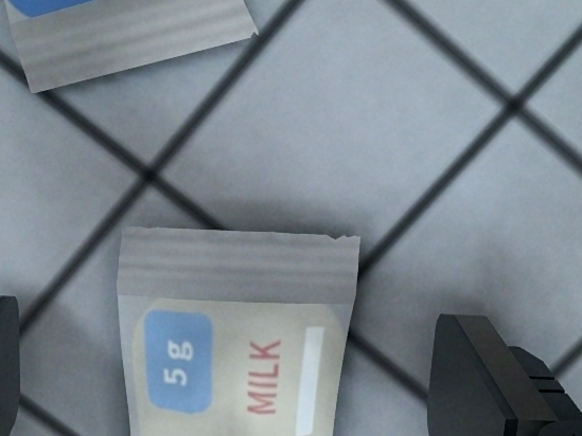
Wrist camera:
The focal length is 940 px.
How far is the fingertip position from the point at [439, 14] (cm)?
6.5 cm
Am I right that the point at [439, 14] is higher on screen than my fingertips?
yes
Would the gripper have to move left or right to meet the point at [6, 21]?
left
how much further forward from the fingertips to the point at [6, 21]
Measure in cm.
1.1 cm
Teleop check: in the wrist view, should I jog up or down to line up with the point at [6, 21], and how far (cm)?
up: 5.3 cm
